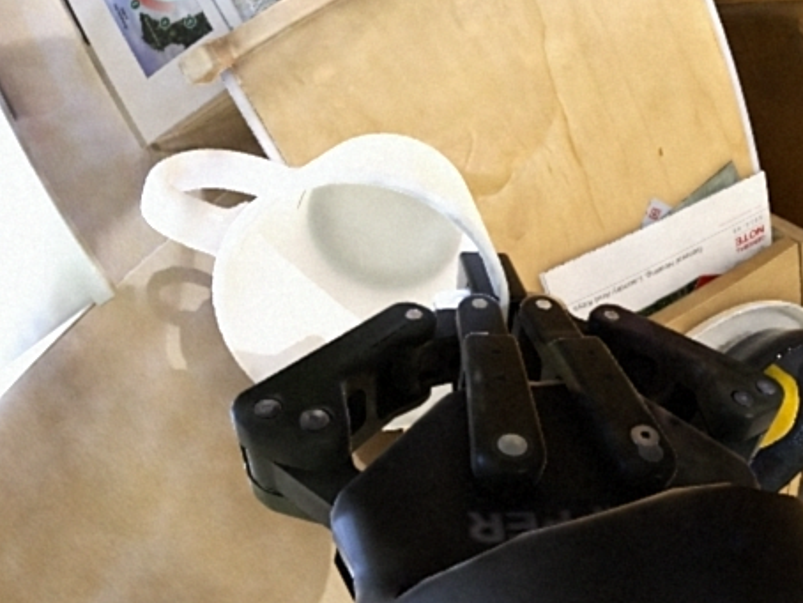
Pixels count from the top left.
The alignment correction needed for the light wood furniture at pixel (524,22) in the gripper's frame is 5.2 centimetres to the right and 10.4 centimetres up.
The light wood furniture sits 27.8 centimetres from the camera.
